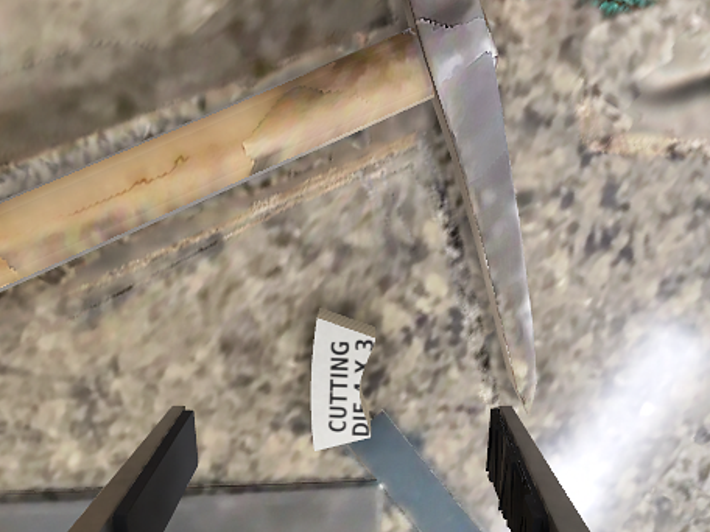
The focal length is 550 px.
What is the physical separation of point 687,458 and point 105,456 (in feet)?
0.794

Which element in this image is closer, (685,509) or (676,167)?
(676,167)

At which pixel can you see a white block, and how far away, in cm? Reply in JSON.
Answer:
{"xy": [340, 357], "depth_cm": 20.4}

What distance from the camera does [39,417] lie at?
0.227 metres

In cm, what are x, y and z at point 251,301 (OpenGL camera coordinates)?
(-4.0, -1.4, -21.3)

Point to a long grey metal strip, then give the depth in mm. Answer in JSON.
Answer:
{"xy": [312, 509], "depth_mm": 232}

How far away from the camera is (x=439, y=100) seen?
175 mm

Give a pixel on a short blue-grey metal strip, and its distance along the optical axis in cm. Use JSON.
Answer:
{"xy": [405, 476], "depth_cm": 22.6}

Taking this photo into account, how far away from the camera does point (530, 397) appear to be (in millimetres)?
202

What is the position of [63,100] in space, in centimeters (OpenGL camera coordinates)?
(-10.3, 5.8, -19.7)

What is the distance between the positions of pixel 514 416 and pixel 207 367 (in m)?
0.122

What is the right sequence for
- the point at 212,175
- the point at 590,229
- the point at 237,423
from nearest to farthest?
the point at 212,175 → the point at 590,229 → the point at 237,423

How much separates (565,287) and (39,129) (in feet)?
0.661

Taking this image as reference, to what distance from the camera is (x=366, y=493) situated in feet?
0.754

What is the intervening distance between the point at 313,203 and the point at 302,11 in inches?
2.56

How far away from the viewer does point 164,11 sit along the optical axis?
0.189m

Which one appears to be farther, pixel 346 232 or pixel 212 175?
pixel 346 232

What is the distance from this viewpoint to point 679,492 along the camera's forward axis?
22.8cm

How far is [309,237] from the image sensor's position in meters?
0.206

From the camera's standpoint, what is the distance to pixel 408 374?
8.60 inches
